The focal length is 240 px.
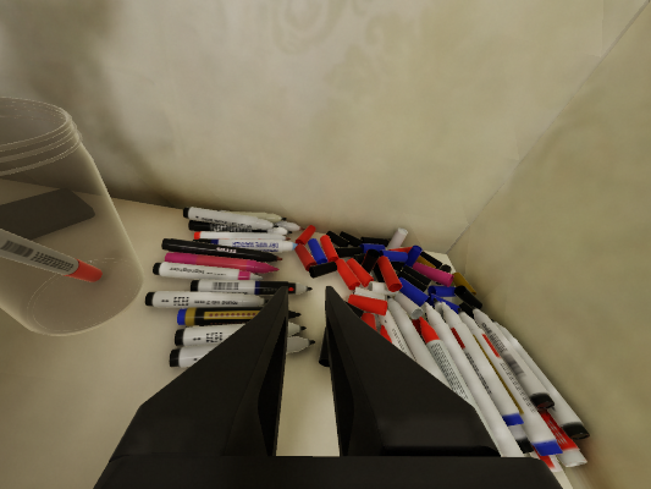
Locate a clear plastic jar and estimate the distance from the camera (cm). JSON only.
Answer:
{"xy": [42, 227], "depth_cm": 13.1}

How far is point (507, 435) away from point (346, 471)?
244 mm

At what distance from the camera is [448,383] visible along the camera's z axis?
22.8cm

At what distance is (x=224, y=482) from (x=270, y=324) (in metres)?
0.041

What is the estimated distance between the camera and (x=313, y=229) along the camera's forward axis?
0.366 meters

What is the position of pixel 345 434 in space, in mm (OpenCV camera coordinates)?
(5, 64, 82)

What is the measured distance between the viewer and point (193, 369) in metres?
0.051

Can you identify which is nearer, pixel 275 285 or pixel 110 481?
pixel 110 481

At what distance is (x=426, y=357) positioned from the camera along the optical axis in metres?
0.239

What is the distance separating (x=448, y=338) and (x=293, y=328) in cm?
15.9

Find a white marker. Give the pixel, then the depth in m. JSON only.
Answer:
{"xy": [489, 377], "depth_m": 0.234}

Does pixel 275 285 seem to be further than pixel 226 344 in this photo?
Yes

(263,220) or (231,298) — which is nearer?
(231,298)

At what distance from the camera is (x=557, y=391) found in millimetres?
235

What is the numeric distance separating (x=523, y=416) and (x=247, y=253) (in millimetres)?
310

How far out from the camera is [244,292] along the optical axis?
0.851 feet

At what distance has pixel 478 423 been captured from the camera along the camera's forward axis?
0.143ft

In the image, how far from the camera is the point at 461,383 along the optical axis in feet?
0.738

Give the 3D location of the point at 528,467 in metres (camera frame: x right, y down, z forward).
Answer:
(0.029, 0.032, 0.039)
